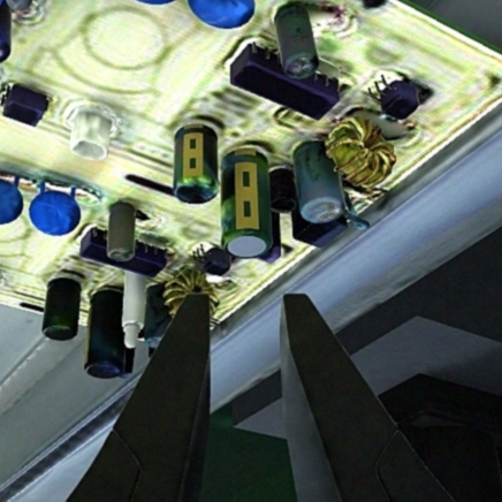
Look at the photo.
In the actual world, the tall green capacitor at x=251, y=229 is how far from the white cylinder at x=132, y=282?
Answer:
52 mm
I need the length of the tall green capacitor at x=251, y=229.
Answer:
21 mm
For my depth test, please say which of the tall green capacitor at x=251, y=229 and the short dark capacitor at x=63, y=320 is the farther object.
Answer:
the short dark capacitor
